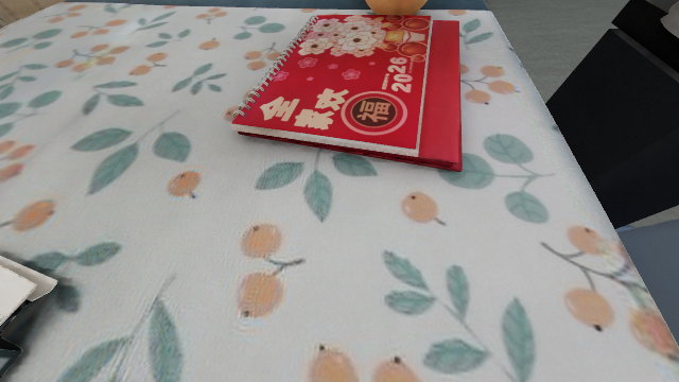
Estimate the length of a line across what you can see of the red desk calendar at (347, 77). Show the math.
True size ≈ 17.3 cm
Edges: (272, 65), (460, 96)
Size in the image = √((460 - 272)² + (96 - 65)²) = 191 px
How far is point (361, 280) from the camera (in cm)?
11.6
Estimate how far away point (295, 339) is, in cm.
10.3
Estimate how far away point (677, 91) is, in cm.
19.1
